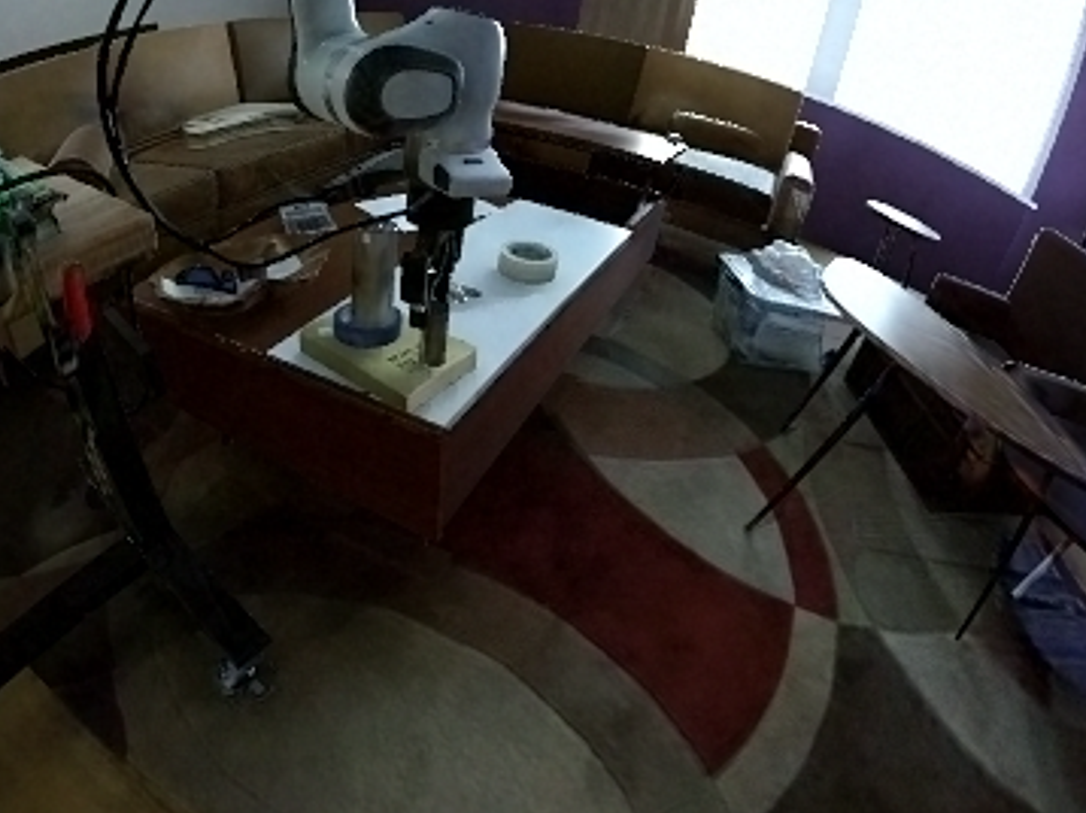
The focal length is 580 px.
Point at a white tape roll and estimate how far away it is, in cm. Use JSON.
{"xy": [532, 268], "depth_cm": 96.0}
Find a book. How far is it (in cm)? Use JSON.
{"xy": [408, 392], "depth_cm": 66.6}
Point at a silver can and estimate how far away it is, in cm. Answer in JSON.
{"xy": [374, 247], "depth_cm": 63.4}
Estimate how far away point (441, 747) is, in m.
0.77
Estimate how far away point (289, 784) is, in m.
0.69
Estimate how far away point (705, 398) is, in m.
1.52
